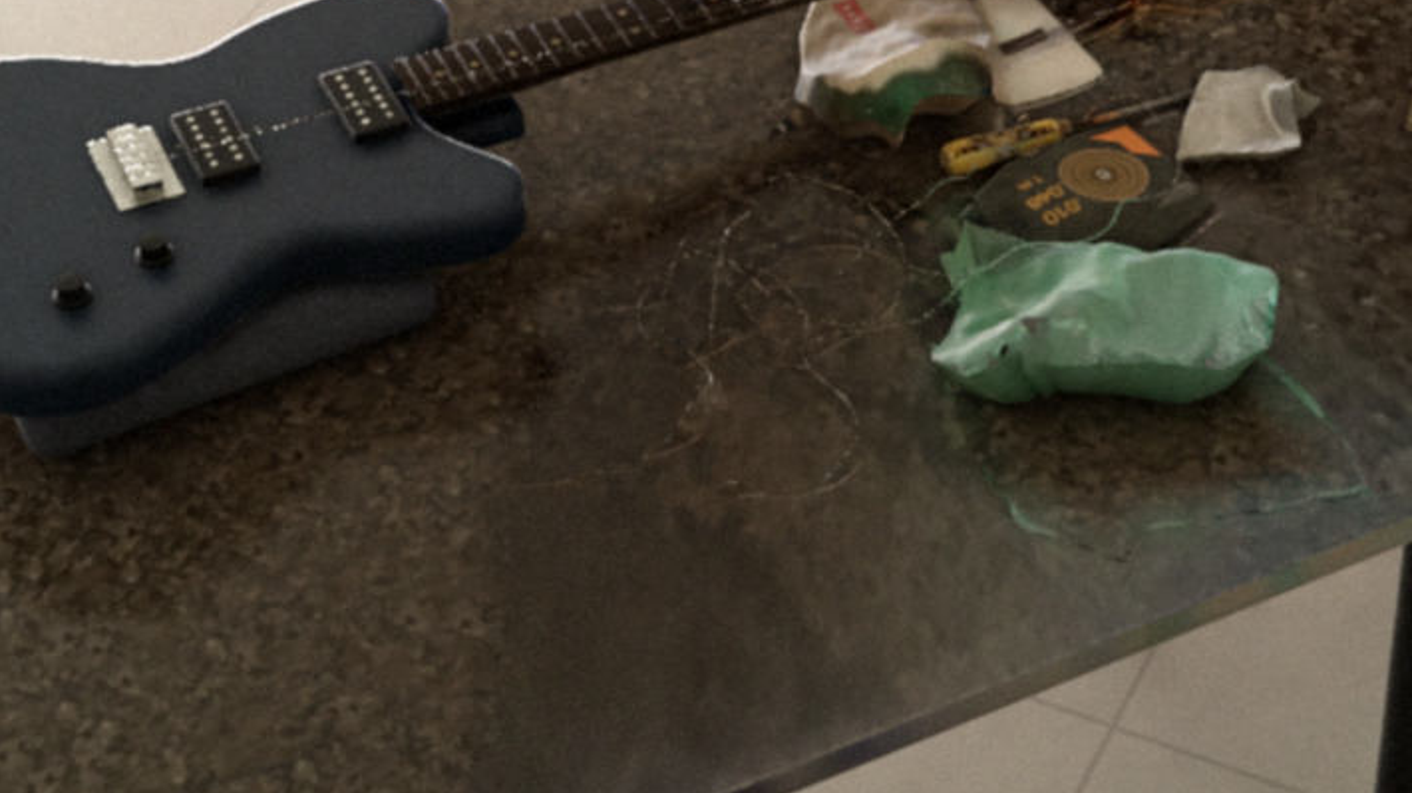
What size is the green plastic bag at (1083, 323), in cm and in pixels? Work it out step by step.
Actual span: about 19.5 cm
Edge pixels: (958, 309), (1269, 345)
Apparent span = sqrt((1269 - 958)^2 + (345 - 309)^2) = 313 px
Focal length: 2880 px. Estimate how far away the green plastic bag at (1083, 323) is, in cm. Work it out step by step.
Distance from the camera = focal length * actual span / apparent span = 2880 * 19.5 / 313 = 179.4 cm
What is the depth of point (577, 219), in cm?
183.6
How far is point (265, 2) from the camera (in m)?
3.290
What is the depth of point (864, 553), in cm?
161.5
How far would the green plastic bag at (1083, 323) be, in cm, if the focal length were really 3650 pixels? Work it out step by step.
Distance from the camera = focal length * actual span / apparent span = 3650 * 19.5 / 313 = 227.4 cm
